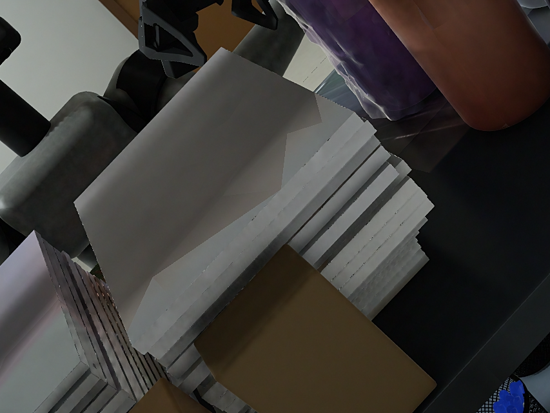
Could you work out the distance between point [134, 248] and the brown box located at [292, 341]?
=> roughly 0.143 m
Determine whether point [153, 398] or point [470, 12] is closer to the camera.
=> point [153, 398]
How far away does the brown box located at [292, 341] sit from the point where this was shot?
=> roughly 0.383 m
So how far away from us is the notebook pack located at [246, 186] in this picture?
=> roughly 0.436 m
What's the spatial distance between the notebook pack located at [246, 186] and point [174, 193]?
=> roughly 0.075 m
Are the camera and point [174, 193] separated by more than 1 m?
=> no
